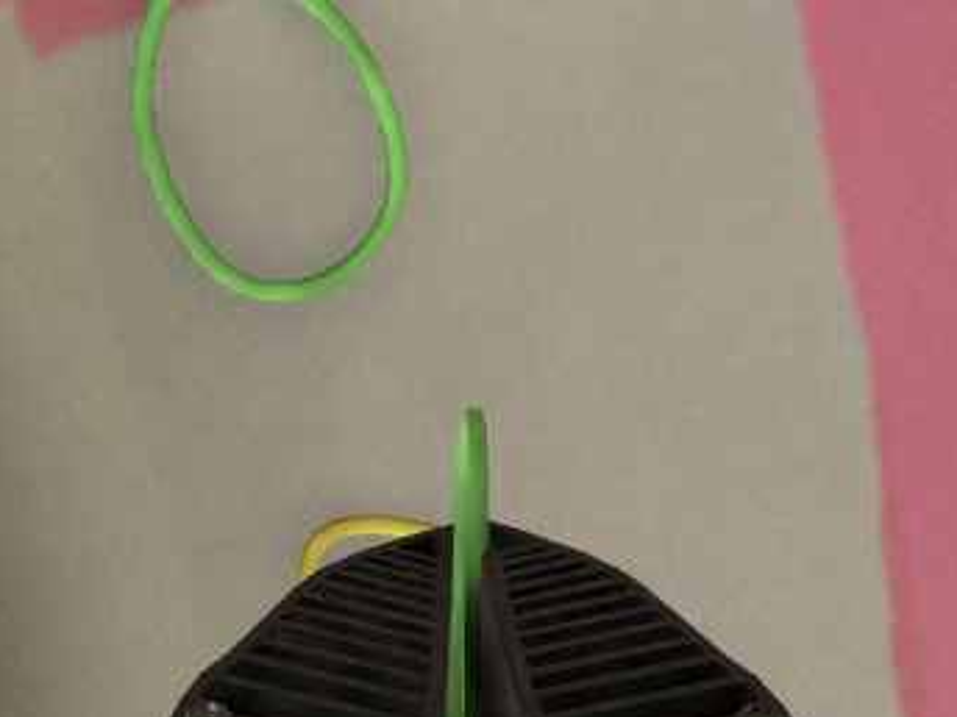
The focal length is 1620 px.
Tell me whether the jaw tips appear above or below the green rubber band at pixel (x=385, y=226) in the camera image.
below
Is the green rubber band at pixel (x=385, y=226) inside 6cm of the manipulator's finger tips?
nope
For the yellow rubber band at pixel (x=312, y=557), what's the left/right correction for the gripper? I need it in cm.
left 2.0cm
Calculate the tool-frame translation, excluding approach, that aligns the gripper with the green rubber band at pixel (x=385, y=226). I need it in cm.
left 0.9cm; up 2.6cm
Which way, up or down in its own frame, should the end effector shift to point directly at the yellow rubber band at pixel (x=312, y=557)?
down
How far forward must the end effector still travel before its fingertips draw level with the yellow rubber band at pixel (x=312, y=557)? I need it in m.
0.066m
